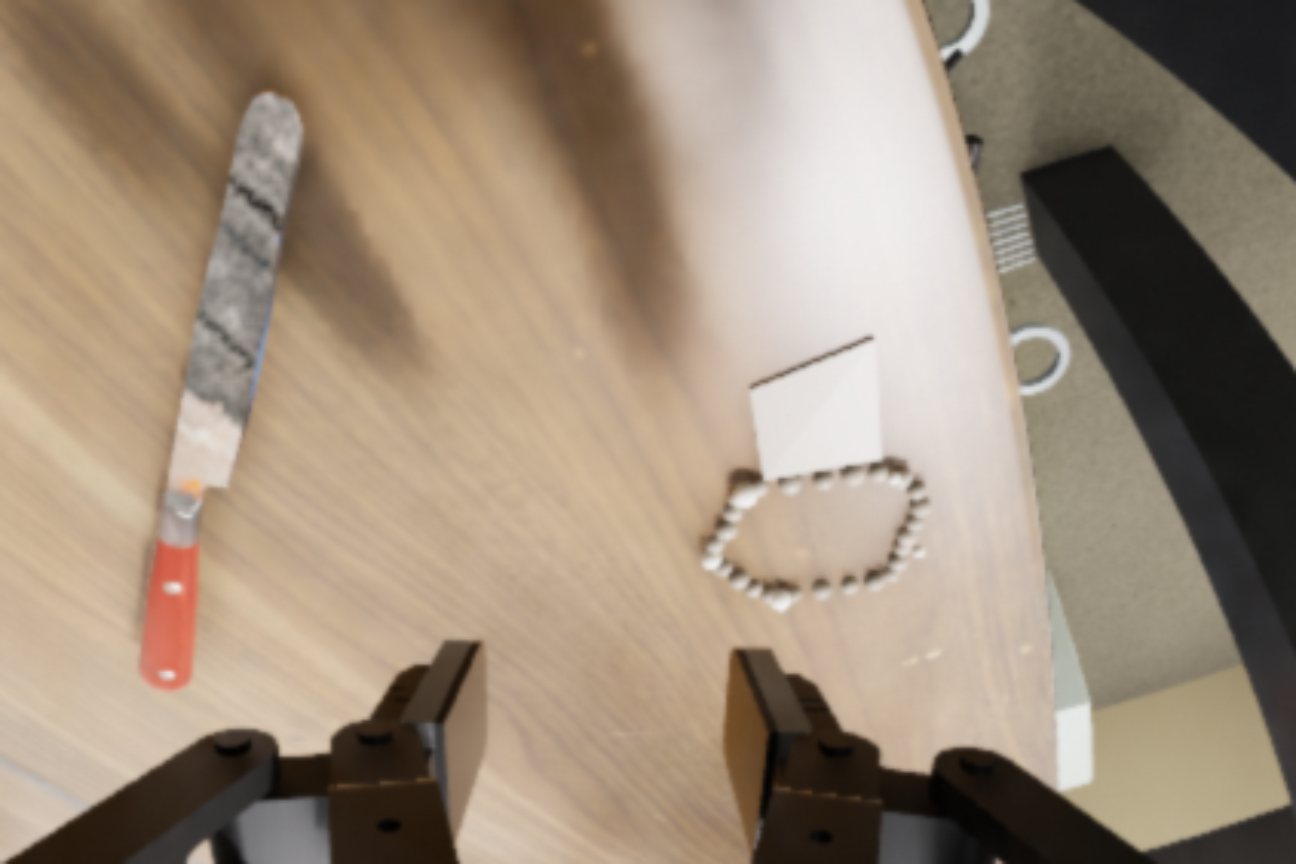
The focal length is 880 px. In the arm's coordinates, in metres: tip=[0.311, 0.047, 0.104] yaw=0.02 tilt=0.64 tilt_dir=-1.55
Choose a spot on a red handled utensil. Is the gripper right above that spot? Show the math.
Red handled utensil: at (240, 243)
Spot straight below the gripper: (612, 434)
Offset right in the image ~ -0.072 m
Offset up in the image ~ 0.054 m
Image right, in the arm's axes = (cos(yaw), sin(yaw)) = (cos(0.02), sin(0.02)) = (1.000, 0.020)
Image up, in the arm's axes = (-sin(yaw), cos(yaw)) = (-0.020, 1.000)
Move = offset right * image right + offset up * image up = -0.072 * (1.000, 0.020) + 0.054 * (-0.020, 1.000) = (-0.073, 0.053) m
Goal = tip + move = (0.311, 0.047) + (-0.073, 0.053) = (0.238, 0.100) m
Length of the move = sqrt((-0.073)**2 + 0.053**2) = 0.090 m
Lined up (within 0.02 m)? 0.090 >= 0.02, so no
